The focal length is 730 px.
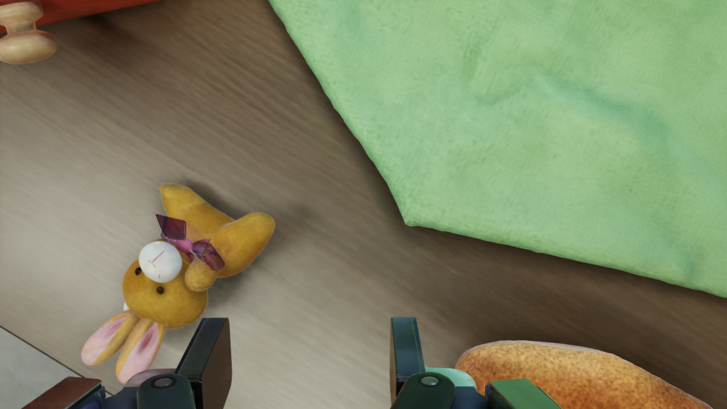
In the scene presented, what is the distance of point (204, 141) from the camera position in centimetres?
32.2

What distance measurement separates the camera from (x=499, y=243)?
313mm

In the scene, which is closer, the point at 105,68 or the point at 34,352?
the point at 105,68

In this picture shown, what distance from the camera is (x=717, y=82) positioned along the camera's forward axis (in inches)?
11.87

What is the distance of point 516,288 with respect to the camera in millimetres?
314

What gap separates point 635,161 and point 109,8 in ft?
0.76

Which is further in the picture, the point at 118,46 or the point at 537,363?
the point at 118,46

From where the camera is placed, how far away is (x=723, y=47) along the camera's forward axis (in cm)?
30.0

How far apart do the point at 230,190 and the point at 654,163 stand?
0.18m

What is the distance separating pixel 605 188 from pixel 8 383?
3.350 feet

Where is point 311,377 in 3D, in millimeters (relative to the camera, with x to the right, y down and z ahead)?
(-23, 76, 322)

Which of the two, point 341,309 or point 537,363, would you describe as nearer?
point 537,363

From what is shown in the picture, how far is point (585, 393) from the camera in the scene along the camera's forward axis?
0.26 m

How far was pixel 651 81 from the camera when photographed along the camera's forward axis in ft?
0.99

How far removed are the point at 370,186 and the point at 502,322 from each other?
82 millimetres

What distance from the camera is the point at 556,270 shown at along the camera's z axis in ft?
1.02

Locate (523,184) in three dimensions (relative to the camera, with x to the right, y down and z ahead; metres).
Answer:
(0.066, -0.008, 0.302)
